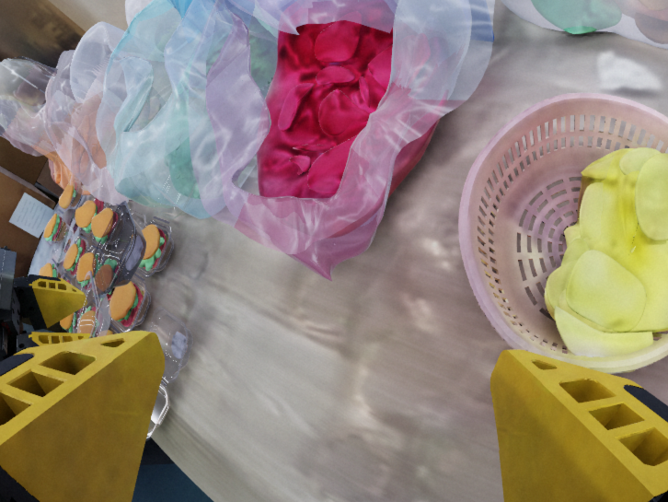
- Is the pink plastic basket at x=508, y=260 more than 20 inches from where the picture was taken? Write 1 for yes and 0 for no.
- 0
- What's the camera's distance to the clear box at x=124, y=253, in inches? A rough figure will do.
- Around 14 inches.
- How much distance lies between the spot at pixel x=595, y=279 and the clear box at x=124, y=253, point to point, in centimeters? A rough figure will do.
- Around 41 centimeters.
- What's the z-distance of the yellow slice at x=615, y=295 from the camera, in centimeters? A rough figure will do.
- Around 21 centimeters.
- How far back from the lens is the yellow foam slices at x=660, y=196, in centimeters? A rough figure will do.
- Around 20 centimeters.
